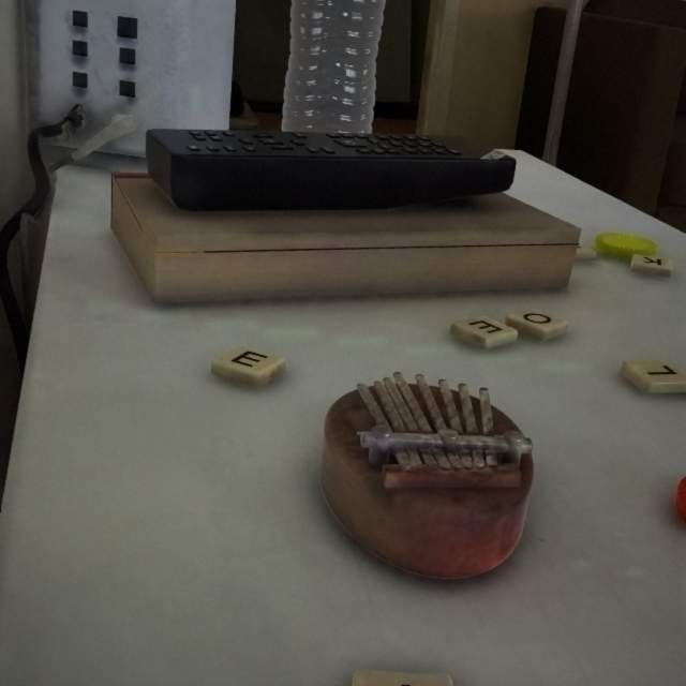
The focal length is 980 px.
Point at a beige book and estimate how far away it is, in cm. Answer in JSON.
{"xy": [250, 253], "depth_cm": 38.3}
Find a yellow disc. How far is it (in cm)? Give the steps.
Position in the image: (616, 240)
Edge pixels: (595, 240), (657, 253)
Span in pixels = √((657 − 595)² + (253 − 240)²) = 63 px
Physical span ≈ 3.2 cm
Depth = focal length × physical span / span in pixels = 980 × 3.2 / 63 = 49.8 cm
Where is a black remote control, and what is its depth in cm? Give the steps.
Position in the image: (360, 168)
Edge pixels: (147, 169), (515, 169)
Span in pixels = 515 − 147 = 368 px
Physical span ≈ 16.4 cm
Depth = focal length × physical span / span in pixels = 980 × 16.4 / 368 = 43.7 cm
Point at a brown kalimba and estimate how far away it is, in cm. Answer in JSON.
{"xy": [470, 504], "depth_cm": 22.1}
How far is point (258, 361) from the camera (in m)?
0.32
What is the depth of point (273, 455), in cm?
27.5
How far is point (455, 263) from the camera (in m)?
0.42
